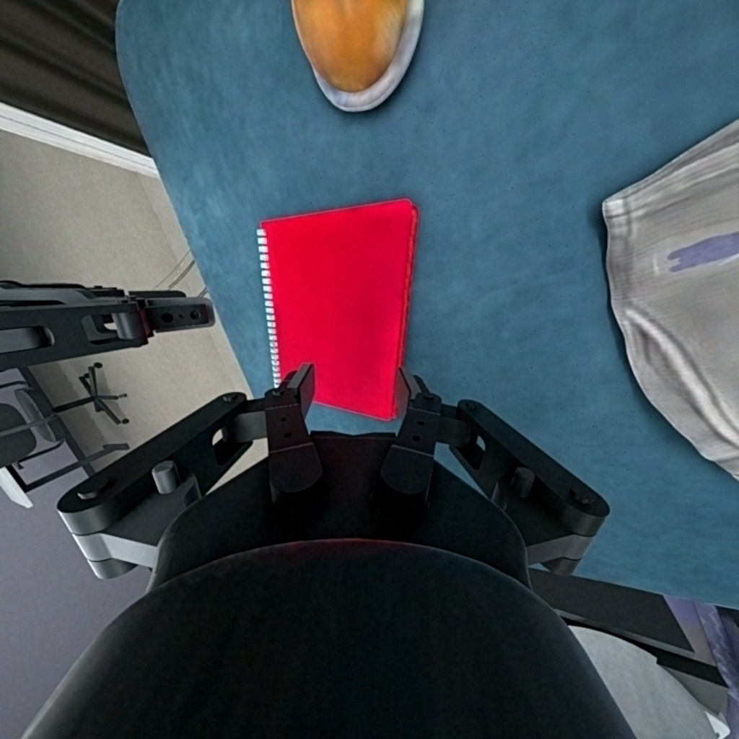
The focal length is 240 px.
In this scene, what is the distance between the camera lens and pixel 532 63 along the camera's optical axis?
158mm

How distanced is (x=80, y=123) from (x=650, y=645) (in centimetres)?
103.6

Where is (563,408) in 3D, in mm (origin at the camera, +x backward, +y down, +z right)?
(-216, 34, 172)

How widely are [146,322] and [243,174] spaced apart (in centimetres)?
21.8

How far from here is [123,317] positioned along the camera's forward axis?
0.436 feet

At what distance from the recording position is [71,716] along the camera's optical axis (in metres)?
0.019

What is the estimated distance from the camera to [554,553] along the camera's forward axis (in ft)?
0.213

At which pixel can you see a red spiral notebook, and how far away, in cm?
(347,320), 26.0 cm

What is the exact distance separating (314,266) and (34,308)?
0.191 metres

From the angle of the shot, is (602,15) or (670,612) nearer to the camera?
(602,15)

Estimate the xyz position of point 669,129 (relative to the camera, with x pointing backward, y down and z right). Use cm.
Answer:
(-14.5, -14.3, 17.9)

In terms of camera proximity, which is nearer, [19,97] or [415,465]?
[415,465]

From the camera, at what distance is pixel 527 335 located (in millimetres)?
209

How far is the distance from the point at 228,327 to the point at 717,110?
1.520 feet

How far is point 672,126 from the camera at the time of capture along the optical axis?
0.144m

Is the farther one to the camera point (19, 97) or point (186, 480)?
point (19, 97)

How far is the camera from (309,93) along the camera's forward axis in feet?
0.702

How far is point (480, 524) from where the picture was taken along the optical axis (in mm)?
58
